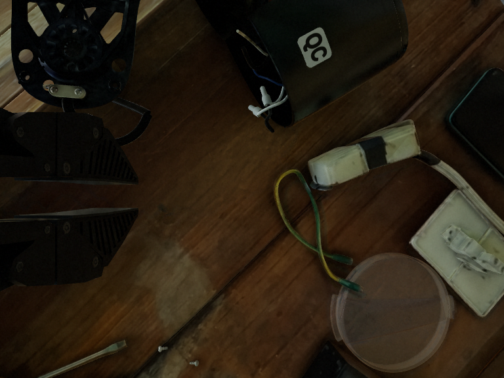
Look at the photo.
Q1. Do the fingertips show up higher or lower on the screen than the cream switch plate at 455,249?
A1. higher

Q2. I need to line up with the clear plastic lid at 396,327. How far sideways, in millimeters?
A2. right by 205 mm

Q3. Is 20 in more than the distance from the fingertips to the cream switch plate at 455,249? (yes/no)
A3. yes

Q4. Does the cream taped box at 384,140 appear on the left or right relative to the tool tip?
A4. right

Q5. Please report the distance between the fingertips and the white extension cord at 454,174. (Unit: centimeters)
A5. about 30.7 cm

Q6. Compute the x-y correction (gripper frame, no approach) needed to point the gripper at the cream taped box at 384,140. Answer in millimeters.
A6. right by 186 mm and up by 46 mm

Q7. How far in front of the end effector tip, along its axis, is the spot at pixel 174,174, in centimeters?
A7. about 12.0 cm

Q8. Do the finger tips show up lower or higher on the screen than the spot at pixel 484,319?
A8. higher

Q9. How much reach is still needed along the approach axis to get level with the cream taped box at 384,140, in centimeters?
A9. about 10.4 cm

